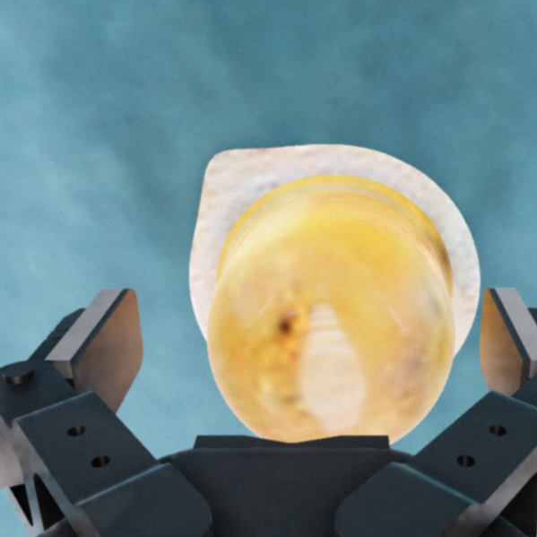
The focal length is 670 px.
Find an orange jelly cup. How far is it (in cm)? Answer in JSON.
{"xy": [281, 279], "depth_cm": 15.1}
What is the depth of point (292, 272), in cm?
15.2
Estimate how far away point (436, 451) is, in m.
0.094
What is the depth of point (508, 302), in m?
0.152
